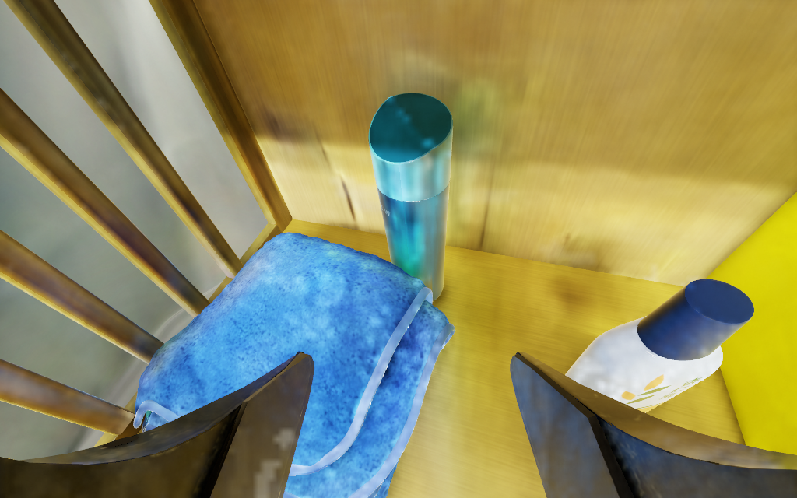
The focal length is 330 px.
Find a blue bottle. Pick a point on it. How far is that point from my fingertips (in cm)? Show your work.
Where the fingertips would meet: pixel (408, 350), depth: about 13.7 cm
Blue bottle: pixel (413, 222), depth: about 23.0 cm
Forward = object depth - fingertip depth = 23.0 - 13.7 = 9.3 cm
Right of the fingertips: about 0.6 cm
Down from the fingertips: about -6.1 cm
Total distance = sqrt(forward^2 + right^2 + down^2) = sqrt(9.3^2 + 0.6^2 + (-6.1)^2) = 11.1 cm
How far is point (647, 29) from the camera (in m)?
0.181
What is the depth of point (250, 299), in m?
0.255
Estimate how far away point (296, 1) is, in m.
0.224
